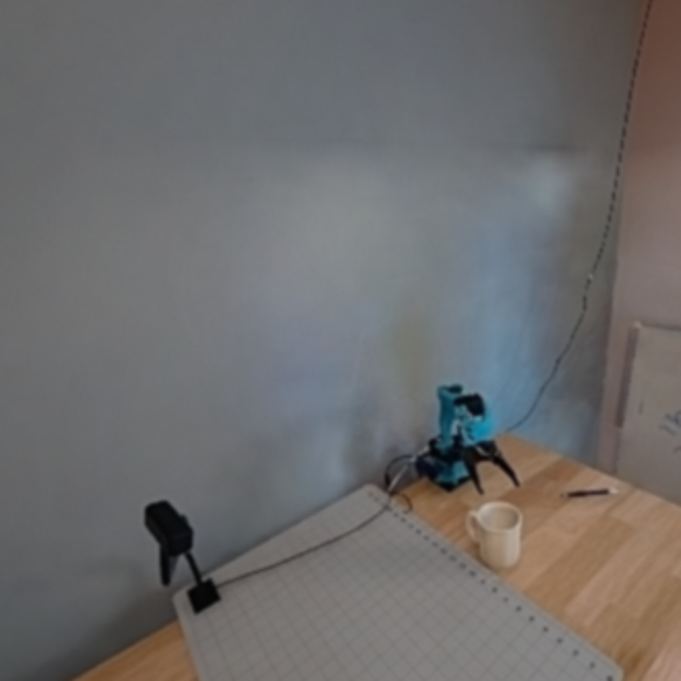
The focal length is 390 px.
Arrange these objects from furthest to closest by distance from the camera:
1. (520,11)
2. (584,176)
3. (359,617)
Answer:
(584,176) → (520,11) → (359,617)

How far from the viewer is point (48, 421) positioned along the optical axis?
28.04 inches

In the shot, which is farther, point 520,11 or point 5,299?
point 520,11

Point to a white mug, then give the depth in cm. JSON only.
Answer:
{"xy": [497, 543], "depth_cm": 58.7}

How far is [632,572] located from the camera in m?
0.523

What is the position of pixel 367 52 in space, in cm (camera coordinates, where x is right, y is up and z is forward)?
(8.7, 52.1, 83.9)

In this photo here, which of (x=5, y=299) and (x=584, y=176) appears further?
(x=584, y=176)

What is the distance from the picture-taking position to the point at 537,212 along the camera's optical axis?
1083 mm

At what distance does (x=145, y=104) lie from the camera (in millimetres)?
720

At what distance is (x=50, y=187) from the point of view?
68.9 cm

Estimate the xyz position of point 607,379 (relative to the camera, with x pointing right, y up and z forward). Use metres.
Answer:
(1.133, -0.175, 1.376)

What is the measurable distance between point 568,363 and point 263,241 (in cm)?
109.9

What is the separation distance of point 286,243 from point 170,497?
0.532 meters

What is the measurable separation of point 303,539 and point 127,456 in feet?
1.189

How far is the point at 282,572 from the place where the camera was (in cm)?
73.6

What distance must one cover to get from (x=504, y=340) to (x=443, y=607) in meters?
0.775

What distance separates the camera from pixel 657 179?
113.9 centimetres

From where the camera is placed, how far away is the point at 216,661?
59.4cm
